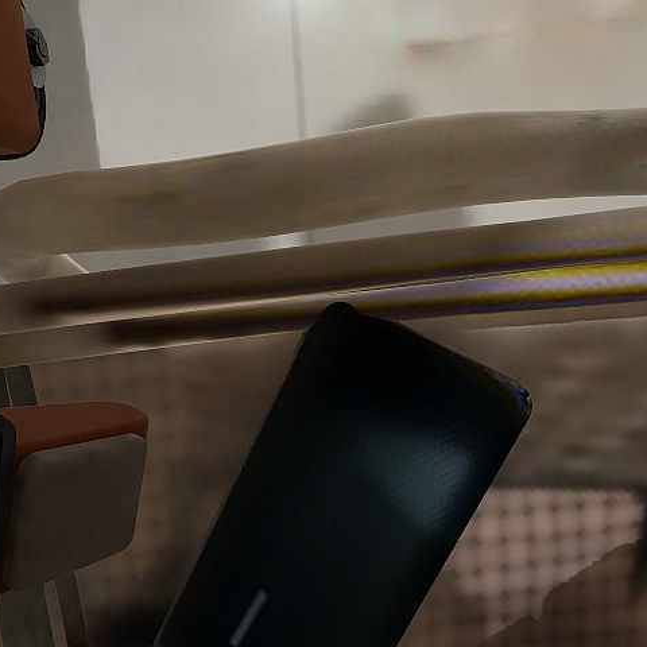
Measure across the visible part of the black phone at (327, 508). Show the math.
Physical size ≈ 6.5 cm
Edge pixels: (238, 465), (443, 564)
Size in the image = √((443 − 238)² + (564 − 465)²) = 228 px
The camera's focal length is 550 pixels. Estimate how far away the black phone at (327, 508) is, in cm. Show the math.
Depth = focal length × physical size / size in the image = 550 × 6.5 / 228 = 15.7 cm
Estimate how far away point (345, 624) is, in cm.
15.8
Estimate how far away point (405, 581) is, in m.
0.156
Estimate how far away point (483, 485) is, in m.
0.150
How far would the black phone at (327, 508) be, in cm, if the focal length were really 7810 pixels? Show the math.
Depth = focal length × physical size / size in the image = 7810 × 6.5 / 228 = 222.7 cm
